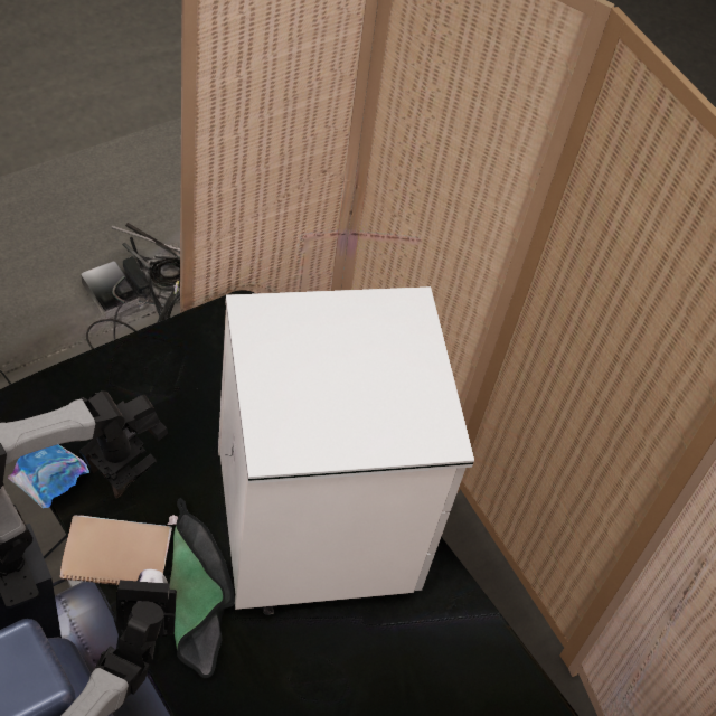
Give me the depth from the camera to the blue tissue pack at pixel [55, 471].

2.63 metres

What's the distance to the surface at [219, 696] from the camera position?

2.42 metres

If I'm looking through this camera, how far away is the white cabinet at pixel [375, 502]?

2.23 metres

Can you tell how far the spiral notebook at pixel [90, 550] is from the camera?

2.56 metres

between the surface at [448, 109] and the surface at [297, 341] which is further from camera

the surface at [448, 109]

